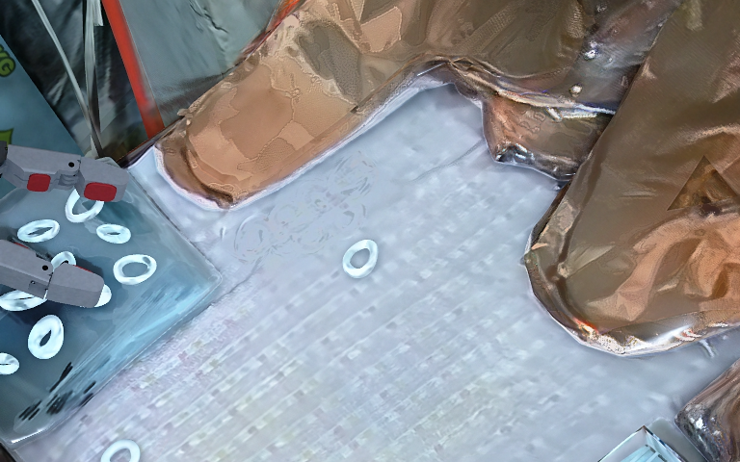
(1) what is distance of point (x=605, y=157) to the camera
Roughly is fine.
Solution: 226 cm
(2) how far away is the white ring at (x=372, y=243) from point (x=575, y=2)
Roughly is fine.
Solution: 34 cm
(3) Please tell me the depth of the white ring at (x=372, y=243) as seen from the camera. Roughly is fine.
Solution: 227 cm
